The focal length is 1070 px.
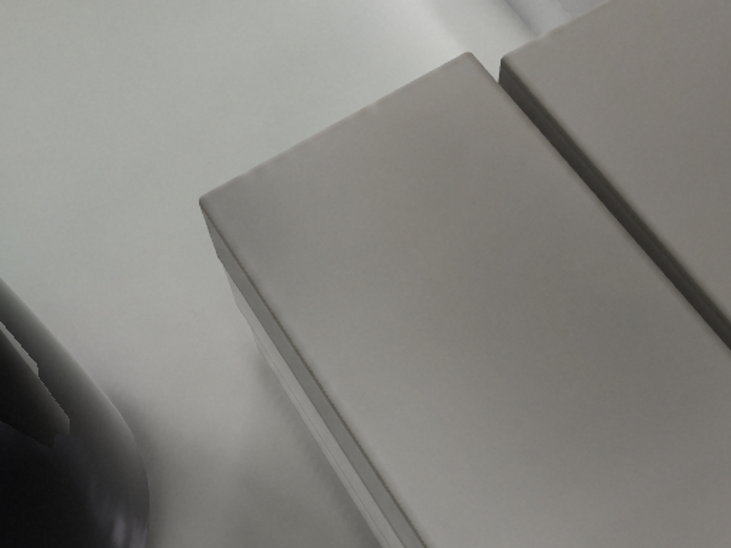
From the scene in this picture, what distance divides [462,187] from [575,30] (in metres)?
0.066

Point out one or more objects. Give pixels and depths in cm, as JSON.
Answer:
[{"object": "flat white box", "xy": [497, 473], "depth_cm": 26.7}]

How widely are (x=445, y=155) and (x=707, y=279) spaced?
80mm

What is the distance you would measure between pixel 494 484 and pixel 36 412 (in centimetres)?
12.2

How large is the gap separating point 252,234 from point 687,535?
0.139 m

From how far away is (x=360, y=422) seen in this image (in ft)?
0.901

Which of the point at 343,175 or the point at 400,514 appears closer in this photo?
the point at 400,514

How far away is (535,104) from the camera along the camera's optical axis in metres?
0.321

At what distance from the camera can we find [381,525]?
0.318 metres

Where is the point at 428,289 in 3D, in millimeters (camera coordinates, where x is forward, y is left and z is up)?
(291, -17, -4)

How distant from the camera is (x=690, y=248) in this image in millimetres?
293

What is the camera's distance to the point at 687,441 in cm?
26.9

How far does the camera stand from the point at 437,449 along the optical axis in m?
0.271

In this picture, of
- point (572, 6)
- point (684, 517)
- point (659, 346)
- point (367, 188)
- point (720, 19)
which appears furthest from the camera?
point (572, 6)

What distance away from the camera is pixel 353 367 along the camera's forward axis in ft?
0.924

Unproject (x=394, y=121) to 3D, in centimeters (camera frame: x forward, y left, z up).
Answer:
(31.7, -0.9, 4.5)

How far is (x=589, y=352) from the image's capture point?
281mm

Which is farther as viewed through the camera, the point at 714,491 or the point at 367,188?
the point at 367,188
